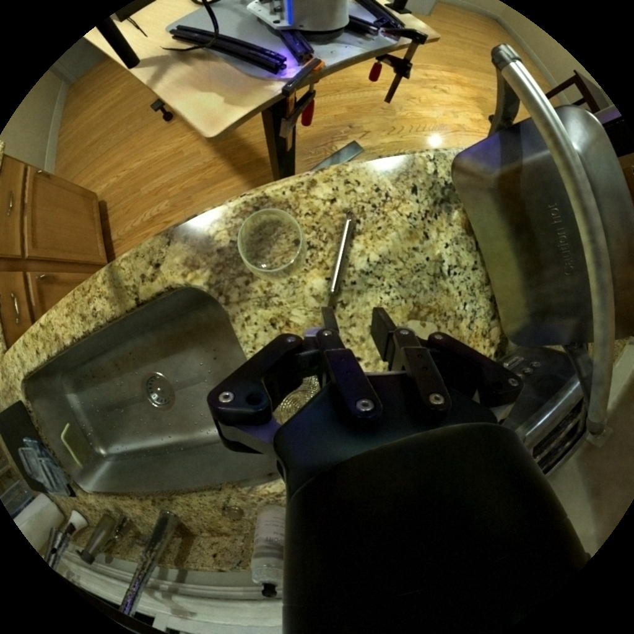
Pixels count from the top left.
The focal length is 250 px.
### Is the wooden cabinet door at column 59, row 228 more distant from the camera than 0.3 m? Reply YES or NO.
YES.

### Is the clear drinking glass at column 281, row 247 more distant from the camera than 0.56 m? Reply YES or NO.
NO.

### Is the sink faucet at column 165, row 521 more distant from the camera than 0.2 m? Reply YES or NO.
YES.

